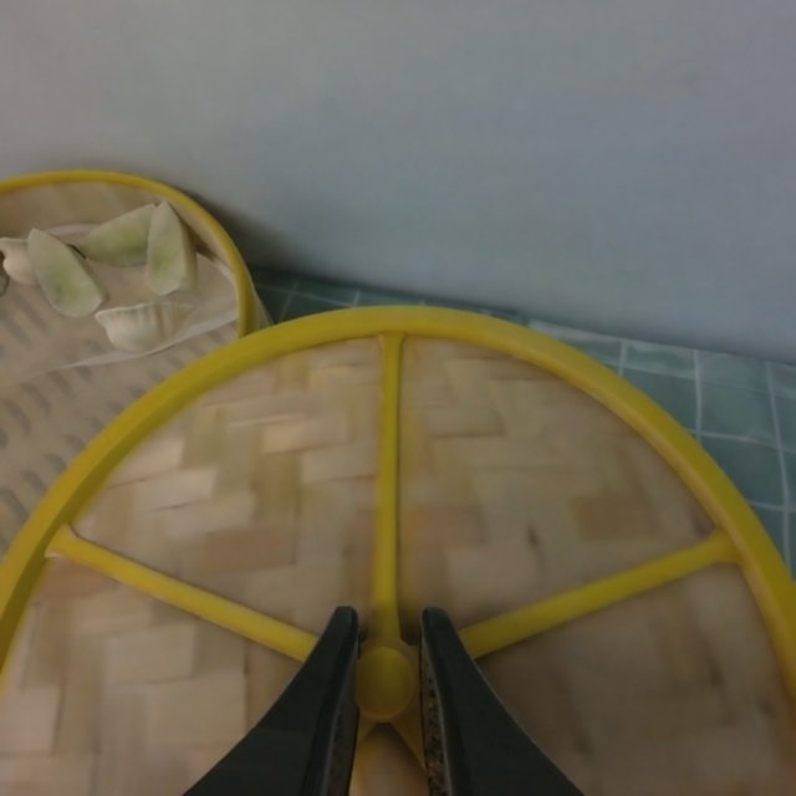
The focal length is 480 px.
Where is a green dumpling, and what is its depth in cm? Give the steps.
Position in the image: (179, 243)
Edges: (148, 248), (195, 248)
Size in the image = 195 - 148 = 47 px
Physical size: about 3.0 cm
Depth = focal length * physical size / size in the image = 480 * 3.0 / 47 = 30.6 cm
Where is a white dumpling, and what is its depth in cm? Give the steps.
Position in the image: (131, 331)
Edges: (145, 302), (153, 348)
Size in the image = sqrt((153 - 145)^2 + (348 - 302)^2) = 47 px
Physical size: about 2.8 cm
Depth = focal length * physical size / size in the image = 480 * 2.8 / 47 = 28.6 cm
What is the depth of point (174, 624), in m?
0.135
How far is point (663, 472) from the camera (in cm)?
16.6
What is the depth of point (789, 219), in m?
0.239
